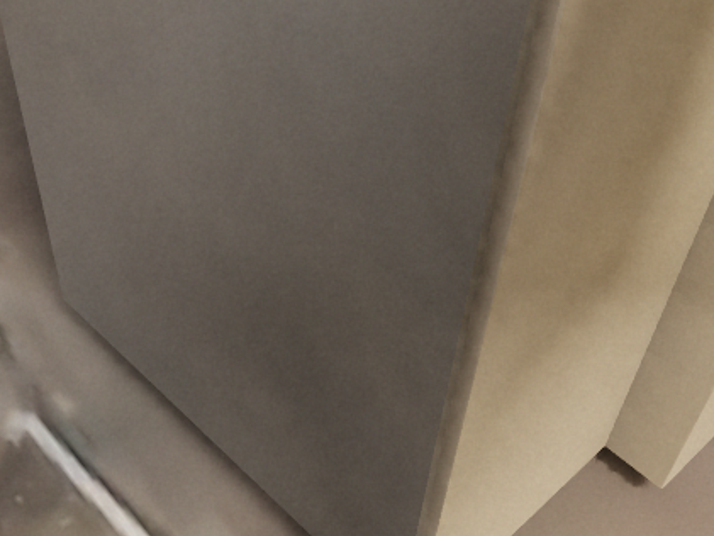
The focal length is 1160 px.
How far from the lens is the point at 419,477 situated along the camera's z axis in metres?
0.809

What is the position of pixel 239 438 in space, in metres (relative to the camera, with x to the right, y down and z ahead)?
(-0.104, 0.152, 1.023)

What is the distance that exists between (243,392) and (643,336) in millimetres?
333

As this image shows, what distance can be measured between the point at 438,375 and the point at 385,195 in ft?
0.422

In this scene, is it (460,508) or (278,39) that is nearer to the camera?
(278,39)

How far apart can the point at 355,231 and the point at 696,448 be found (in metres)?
0.553

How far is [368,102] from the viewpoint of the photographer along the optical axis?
618 millimetres

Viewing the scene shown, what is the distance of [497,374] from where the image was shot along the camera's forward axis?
2.428 ft

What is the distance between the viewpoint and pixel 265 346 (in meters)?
0.879

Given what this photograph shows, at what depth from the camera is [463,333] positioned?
0.681 meters

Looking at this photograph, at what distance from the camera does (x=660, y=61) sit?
2.055 ft

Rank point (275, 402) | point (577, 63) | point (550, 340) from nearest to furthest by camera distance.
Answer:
point (577, 63), point (550, 340), point (275, 402)

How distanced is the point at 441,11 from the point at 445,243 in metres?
0.142

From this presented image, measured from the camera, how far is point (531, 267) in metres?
0.667

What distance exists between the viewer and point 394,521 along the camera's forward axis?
2.886 ft

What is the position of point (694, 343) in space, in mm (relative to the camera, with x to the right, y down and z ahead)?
(273, 62, 966)

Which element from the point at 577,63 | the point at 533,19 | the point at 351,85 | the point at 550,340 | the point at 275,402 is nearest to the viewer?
the point at 533,19

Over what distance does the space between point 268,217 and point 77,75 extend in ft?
0.693

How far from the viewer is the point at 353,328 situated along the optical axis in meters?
0.763

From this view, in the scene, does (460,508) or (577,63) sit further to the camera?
(460,508)

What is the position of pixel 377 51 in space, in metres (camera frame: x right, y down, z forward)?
(0.010, -0.109, 0.590)

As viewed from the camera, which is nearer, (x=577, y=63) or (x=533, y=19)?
(x=533, y=19)

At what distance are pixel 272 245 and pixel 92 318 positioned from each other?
42.1 centimetres
